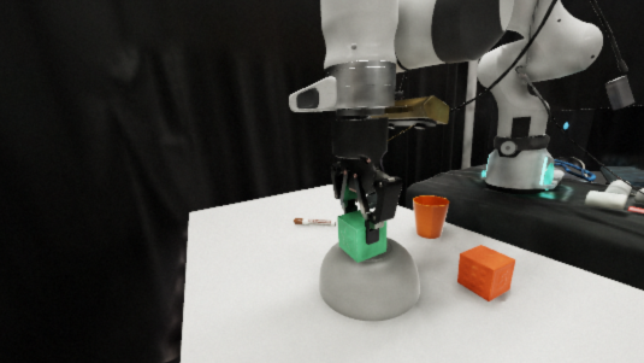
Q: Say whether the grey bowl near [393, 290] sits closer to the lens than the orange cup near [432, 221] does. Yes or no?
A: yes
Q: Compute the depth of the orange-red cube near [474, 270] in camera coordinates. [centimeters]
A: 34.5 centimetres
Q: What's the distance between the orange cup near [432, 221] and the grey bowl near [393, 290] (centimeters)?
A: 25.1 centimetres
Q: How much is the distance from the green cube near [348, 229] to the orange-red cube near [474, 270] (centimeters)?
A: 20.8 centimetres
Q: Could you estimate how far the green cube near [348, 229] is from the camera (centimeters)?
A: 33.9 centimetres
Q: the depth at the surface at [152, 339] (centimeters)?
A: 104.9 centimetres
